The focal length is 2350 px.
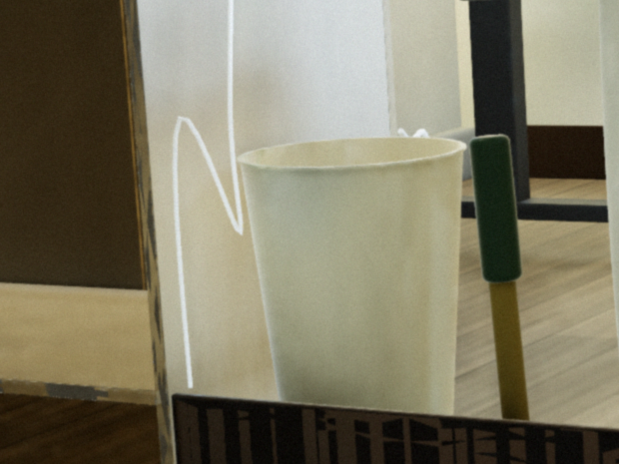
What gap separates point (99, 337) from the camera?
3.019 metres

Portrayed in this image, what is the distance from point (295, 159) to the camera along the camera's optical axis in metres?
2.820

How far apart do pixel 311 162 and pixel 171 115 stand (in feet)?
0.756

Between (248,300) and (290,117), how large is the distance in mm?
237

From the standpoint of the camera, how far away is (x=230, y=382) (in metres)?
2.786

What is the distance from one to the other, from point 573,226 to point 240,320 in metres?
1.710

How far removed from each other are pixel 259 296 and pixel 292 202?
0.800ft

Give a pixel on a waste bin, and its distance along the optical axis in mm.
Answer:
(392,238), 2615 mm

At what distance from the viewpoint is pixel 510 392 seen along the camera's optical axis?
2.501 metres

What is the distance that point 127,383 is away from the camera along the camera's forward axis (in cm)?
273.7

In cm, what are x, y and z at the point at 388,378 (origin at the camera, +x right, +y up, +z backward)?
(9.0, -16.6, -265.1)

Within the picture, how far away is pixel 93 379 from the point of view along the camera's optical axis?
2770 mm

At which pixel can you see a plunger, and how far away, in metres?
(501,276), 2.481 metres

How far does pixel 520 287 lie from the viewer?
3.816 metres

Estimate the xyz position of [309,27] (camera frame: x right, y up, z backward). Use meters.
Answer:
(0.001, 0.252, -2.911)

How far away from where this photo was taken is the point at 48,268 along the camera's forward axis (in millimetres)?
3433
